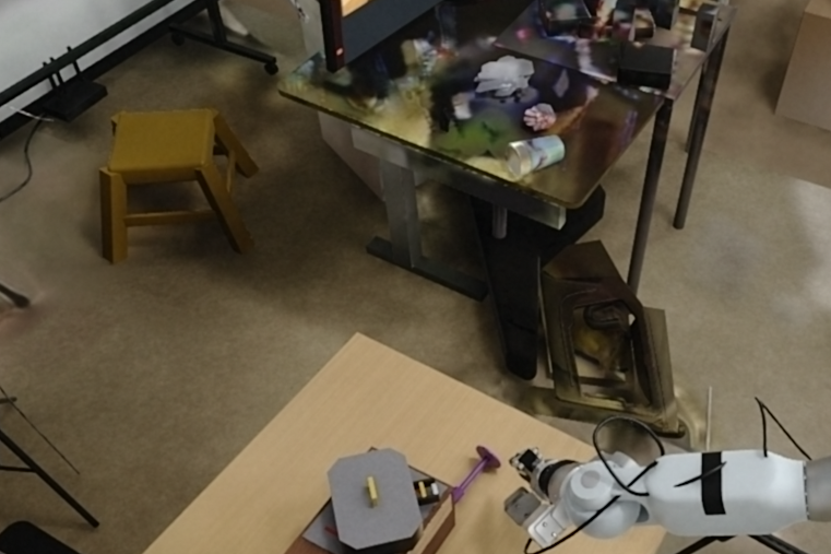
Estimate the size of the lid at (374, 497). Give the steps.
True size ≈ 11.6 cm
Edges: (333, 507), (413, 488)
Apparent size = √((413 − 333)² + (507 − 488)²) = 82 px
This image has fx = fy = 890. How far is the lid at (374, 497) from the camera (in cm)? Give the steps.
Distance from the camera = focal length × true size ÷ apparent size = 890 × 11.6 ÷ 82 = 125.9 cm
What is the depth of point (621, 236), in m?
2.98
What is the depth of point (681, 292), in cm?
283.1
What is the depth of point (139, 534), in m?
2.23
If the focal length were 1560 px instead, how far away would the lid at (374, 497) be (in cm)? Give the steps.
Distance from the camera = focal length × true size ÷ apparent size = 1560 × 11.6 ÷ 82 = 220.7 cm
